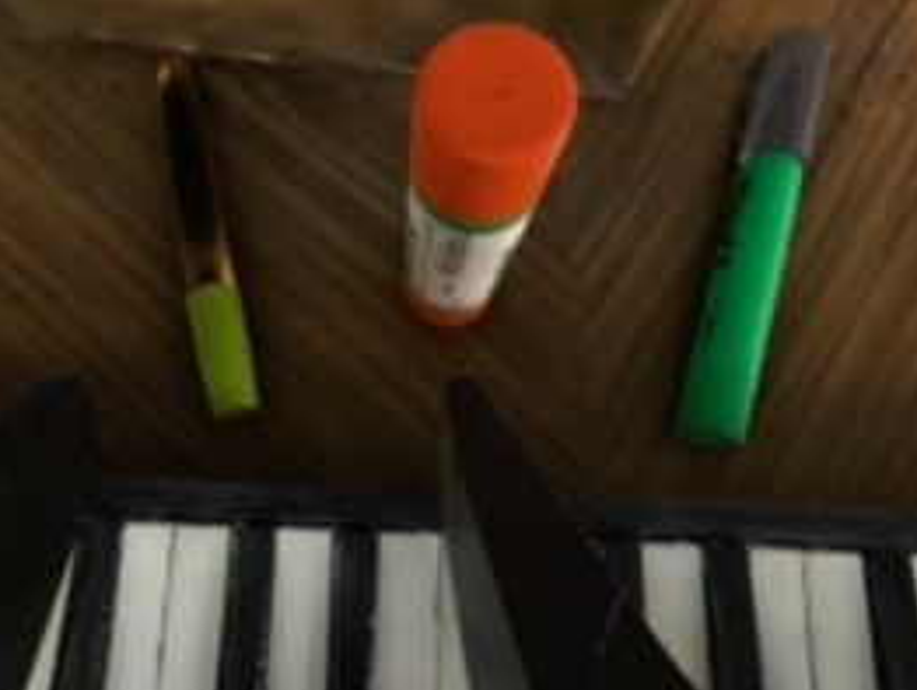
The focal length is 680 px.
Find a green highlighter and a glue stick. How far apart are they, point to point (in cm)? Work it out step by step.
Green highlighter: at (743, 320), depth: about 18.0 cm
Glue stick: at (439, 267), depth: about 15.1 cm
Difference across the image: about 8.4 cm
Depth difference = 18.0 - 15.1 = 2.9 cm
Straight-line distance = sqrt(difference across the image^2 + depth difference^2) = sqrt(8.4^2 + 2.9^2) = 8.9 cm
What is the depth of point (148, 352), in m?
0.199
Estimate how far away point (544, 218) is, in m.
0.207
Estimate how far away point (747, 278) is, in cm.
18.3
